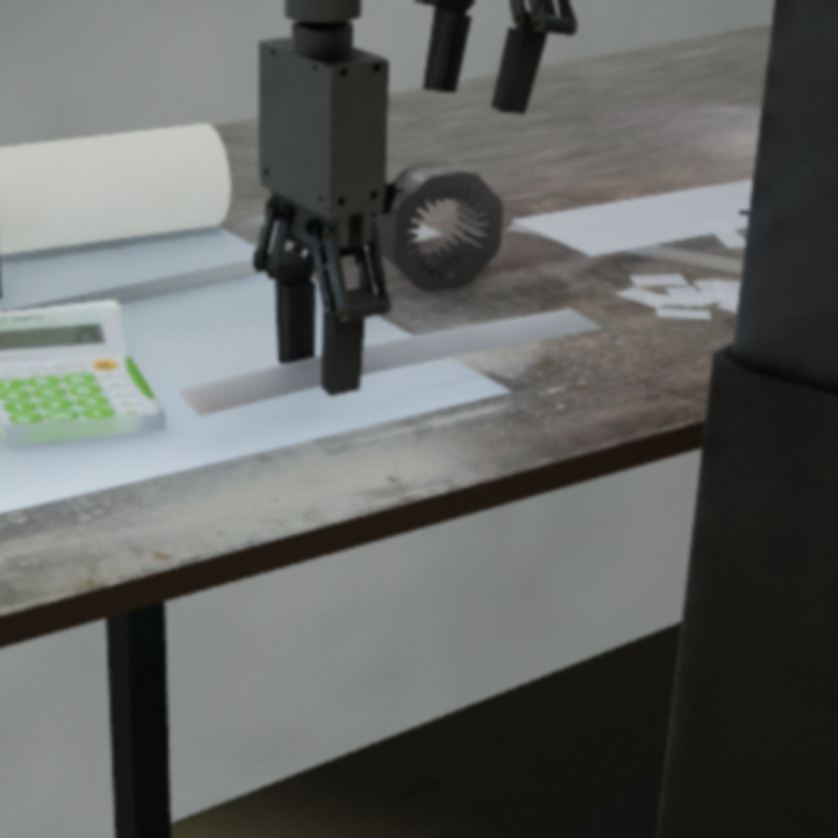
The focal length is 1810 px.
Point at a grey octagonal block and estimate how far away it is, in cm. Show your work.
Location: (477, 228)
Endpoints: (397, 271), (479, 177)
Span in the image = √((479 - 397)² + (271 - 177)²) = 125 px
Actual span ≈ 9.8 cm
Depth = focal length · actual span / span in the image = 1810 · 9.8 / 125 = 141.9 cm
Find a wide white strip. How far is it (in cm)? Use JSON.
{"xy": [657, 219], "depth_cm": 161.6}
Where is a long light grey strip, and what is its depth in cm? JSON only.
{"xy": [574, 324], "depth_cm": 128.6}
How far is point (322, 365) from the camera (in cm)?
117.0
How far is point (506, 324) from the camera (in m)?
1.283
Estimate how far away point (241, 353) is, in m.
1.350
